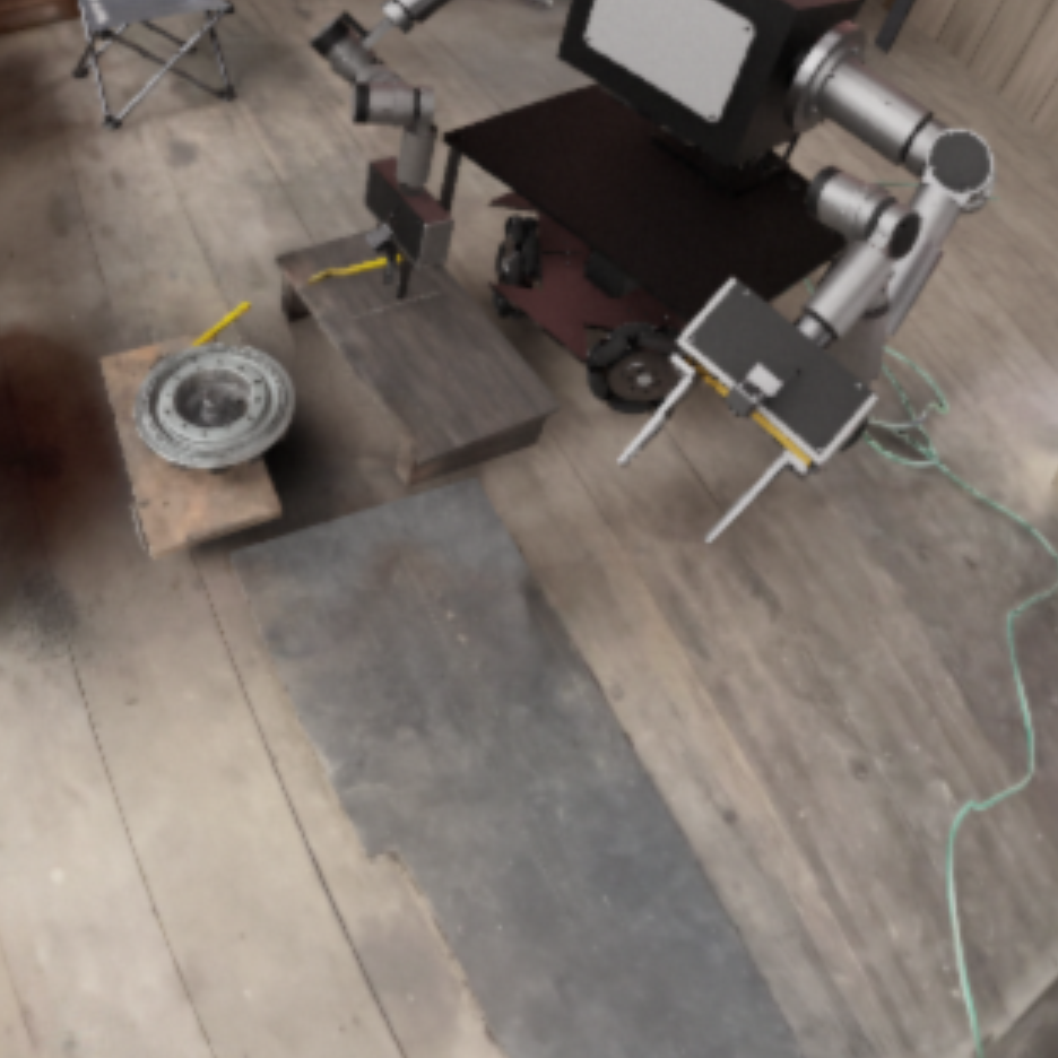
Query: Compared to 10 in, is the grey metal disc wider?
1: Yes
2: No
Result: 2
